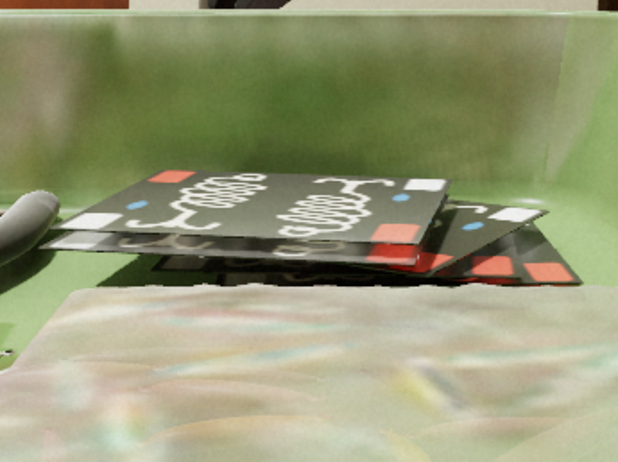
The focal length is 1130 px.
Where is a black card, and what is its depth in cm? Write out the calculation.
Position in the image: (251, 215)
Opposite edges: (100, 200), (435, 212)
Size in the image = √((435 − 100)² + (212 − 200)²) = 335 px
Real size ≈ 6.8 cm
Distance = focal length × real size / size in the image = 1130 × 6.8 / 335 = 22.9 cm
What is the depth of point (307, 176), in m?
0.255
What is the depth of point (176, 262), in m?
0.213
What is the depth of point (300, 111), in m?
0.283
